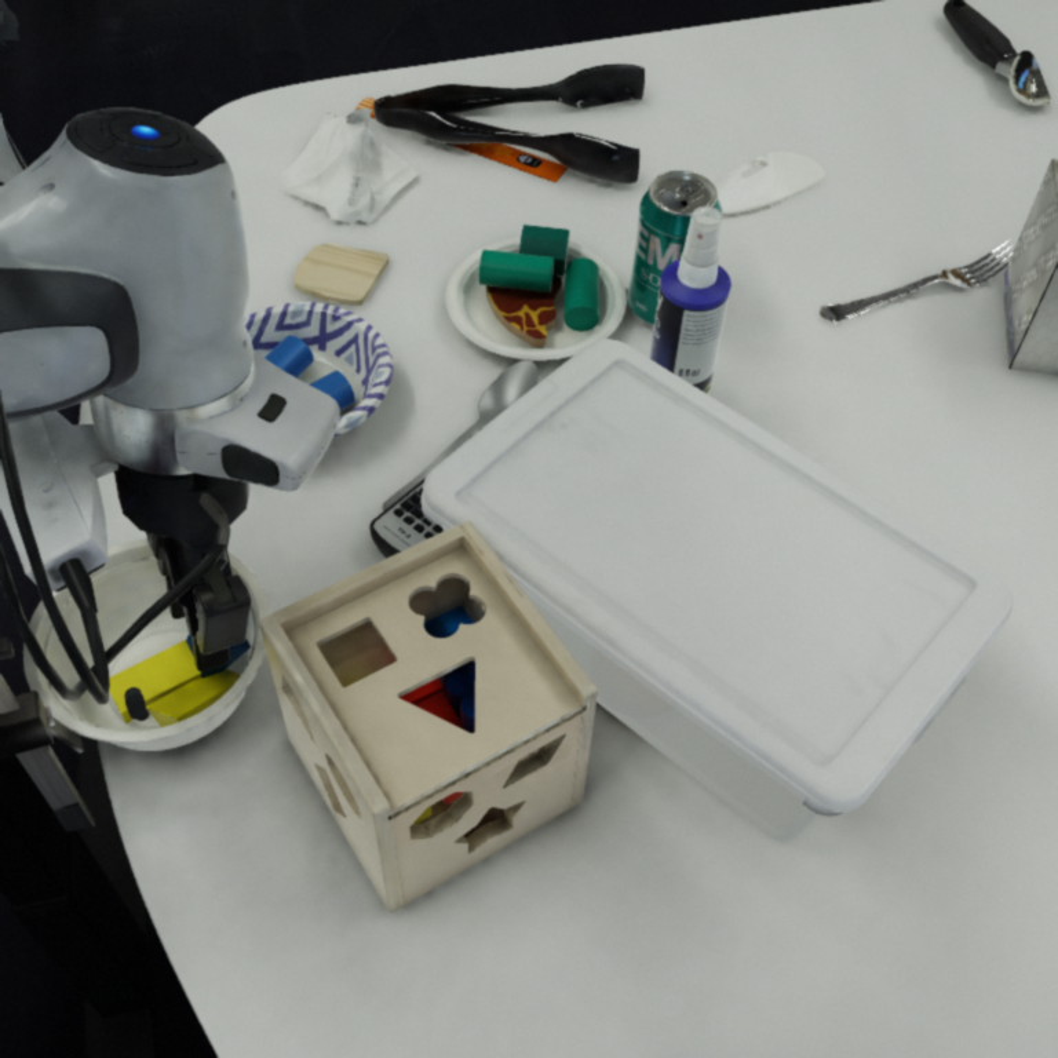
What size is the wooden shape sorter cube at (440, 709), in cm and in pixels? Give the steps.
True size ~ 19.3 cm
Edges: (361, 571), (515, 840)
Apparent size = sqrt((515 - 361)**2 + (840 - 571)**2) = 310 px
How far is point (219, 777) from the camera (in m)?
0.813
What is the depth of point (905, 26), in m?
1.368
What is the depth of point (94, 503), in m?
0.654
